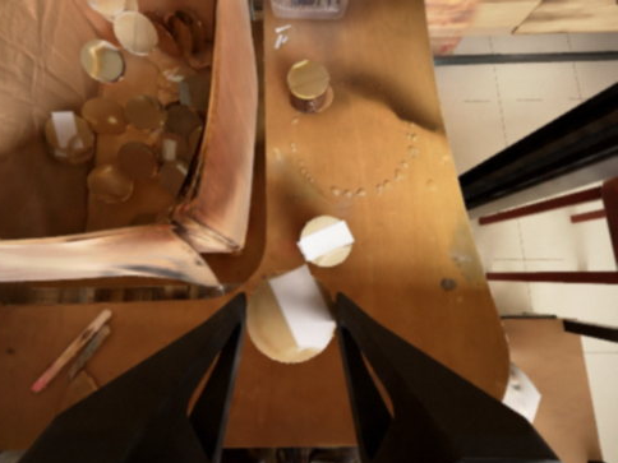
**Give the along-axis distance from the fingertip plane to the clear plastic container located at <277, 9>.
A. 35 millimetres B. 151 millimetres C. 312 millimetres D. 73 millimetres**
C. 312 millimetres

**Need to know: does aligning with the clear plastic container located at <277, 9> require a leftward move of the jaws?
A. Yes B. No**
A. Yes

**Give the vertical distance between the gripper's pointing direction and the clear plastic container located at <277, 9> in the hand-mounted camera view.
A. 227 millimetres down B. 227 millimetres up**
B. 227 millimetres up

